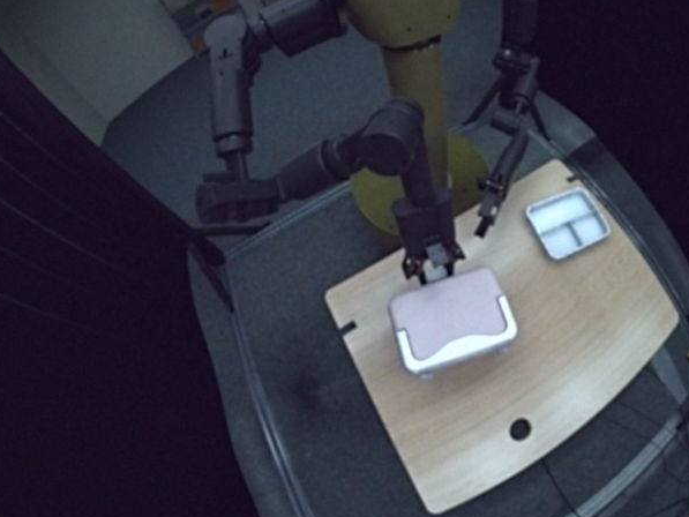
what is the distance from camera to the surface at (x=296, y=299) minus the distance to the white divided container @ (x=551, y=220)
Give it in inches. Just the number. 32.2
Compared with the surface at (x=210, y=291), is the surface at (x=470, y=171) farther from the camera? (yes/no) no
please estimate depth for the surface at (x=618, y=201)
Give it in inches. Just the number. 46.9
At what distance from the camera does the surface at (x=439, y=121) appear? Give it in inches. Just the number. 30.9
